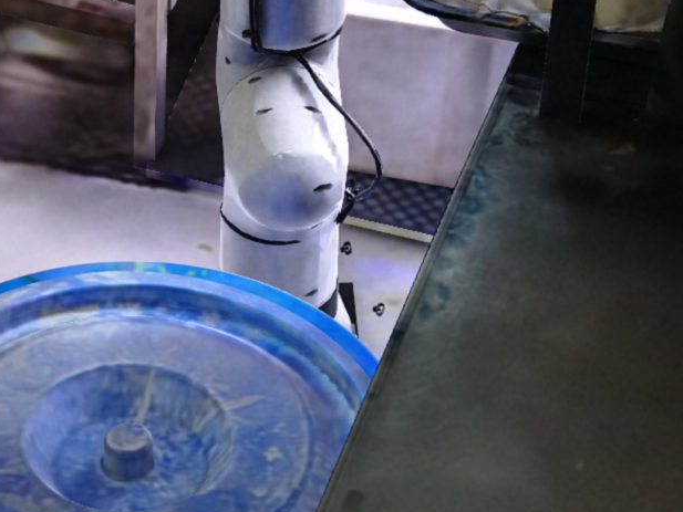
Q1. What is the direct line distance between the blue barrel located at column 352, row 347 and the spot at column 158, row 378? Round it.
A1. It comes to 16 centimetres.

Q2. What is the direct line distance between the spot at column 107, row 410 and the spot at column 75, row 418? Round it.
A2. It comes to 3 centimetres.

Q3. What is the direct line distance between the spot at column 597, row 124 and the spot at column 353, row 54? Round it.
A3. It comes to 104 centimetres.

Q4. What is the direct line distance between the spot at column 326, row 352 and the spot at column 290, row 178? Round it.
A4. It comes to 29 centimetres.

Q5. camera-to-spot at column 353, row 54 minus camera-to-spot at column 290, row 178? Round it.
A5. Something like 47 centimetres.

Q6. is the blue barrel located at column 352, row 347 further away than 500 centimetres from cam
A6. Nope.

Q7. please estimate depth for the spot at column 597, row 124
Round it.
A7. Its depth is about 215 centimetres.

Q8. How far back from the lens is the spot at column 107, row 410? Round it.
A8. The spot at column 107, row 410 sits about 242 centimetres away.

